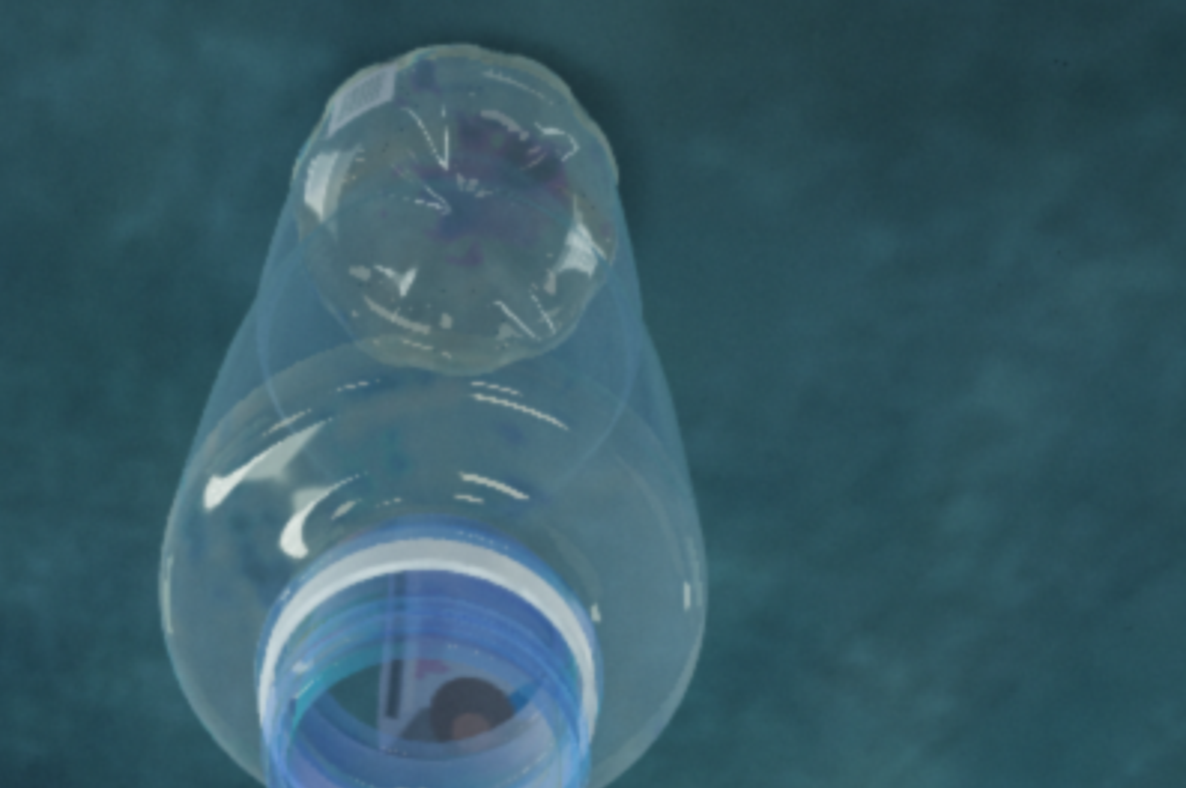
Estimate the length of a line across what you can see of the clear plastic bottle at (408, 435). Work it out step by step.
Actual span ≈ 4.9 cm
Endpoints: (200, 422), (684, 454)
Apparent span = sqrt((684 - 200)^2 + (454 - 422)^2) = 485 px
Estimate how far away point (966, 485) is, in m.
0.338
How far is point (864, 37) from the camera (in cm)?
29.8
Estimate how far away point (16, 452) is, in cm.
33.5
